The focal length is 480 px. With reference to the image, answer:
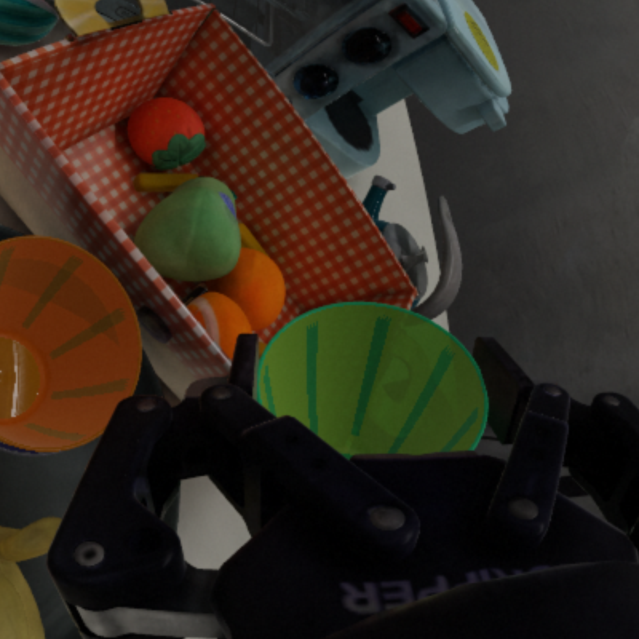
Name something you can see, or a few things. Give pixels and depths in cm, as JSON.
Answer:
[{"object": "strawberry plush toy", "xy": [150, 130], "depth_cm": 28.5}, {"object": "kettle", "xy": [449, 261], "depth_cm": 37.4}, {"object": "green toy", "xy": [211, 237], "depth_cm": 26.9}, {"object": "orange cup", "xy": [56, 363], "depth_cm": 20.9}]

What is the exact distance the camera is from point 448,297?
1.242 feet

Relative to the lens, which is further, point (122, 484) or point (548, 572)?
point (122, 484)

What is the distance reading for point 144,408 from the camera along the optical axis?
0.353ft

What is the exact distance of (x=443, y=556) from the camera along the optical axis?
7.4 centimetres

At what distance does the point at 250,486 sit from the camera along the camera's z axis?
10.1cm

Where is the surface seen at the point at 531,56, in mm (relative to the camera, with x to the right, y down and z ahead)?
(530, -650, 995)

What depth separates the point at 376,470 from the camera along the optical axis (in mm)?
96

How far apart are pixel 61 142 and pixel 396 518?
28.7 centimetres

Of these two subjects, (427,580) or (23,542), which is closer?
(427,580)

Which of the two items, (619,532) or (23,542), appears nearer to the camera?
(619,532)

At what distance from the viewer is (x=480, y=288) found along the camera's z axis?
41.49 inches

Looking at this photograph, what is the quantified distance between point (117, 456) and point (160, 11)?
0.261m

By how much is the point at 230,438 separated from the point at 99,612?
0.159 ft

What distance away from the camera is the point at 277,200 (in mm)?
347

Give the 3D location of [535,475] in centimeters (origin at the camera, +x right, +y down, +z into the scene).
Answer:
(4.3, 3.0, 8.5)

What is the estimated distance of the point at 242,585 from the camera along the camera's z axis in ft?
0.220

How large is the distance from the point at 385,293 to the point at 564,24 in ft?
3.472
